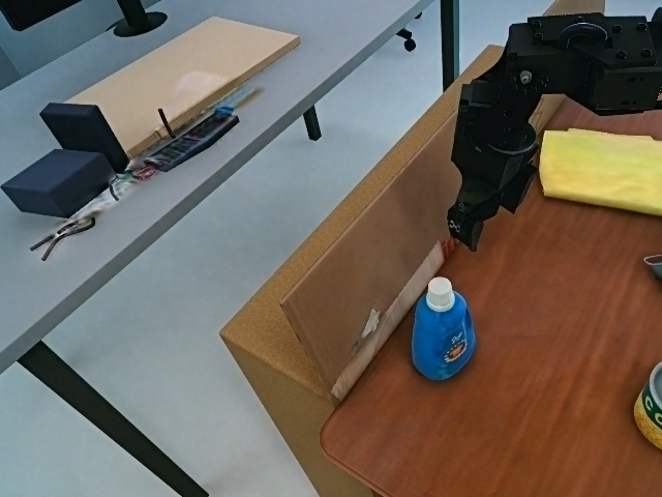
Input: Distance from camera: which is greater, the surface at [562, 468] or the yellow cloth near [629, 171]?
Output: yellow cloth near [629, 171]
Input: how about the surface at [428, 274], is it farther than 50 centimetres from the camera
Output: yes
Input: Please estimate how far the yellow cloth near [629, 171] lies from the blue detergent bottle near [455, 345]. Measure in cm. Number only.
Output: 38.2
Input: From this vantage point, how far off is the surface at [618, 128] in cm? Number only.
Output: 74.5
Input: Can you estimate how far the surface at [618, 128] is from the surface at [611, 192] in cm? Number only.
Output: 15.7
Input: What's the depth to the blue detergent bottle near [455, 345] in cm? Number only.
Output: 49.2
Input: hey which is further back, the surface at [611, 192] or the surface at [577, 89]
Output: surface at [611, 192]
